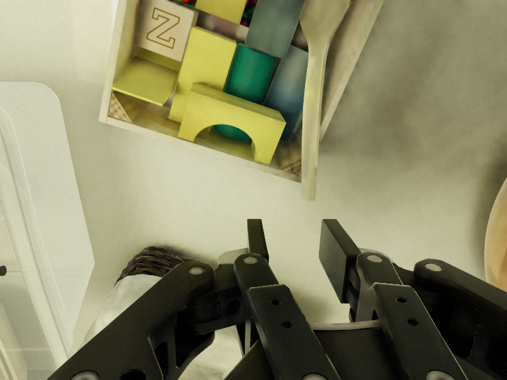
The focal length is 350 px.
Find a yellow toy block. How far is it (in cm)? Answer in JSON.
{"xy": [201, 67], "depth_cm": 22.5}
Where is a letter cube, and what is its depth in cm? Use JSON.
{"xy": [159, 34], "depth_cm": 21.4}
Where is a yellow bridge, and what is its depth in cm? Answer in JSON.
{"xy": [246, 119], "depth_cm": 21.2}
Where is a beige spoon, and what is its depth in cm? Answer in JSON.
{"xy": [321, 30], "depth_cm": 22.8}
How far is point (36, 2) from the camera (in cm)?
23.2
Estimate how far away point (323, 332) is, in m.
0.093
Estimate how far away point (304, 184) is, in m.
0.218
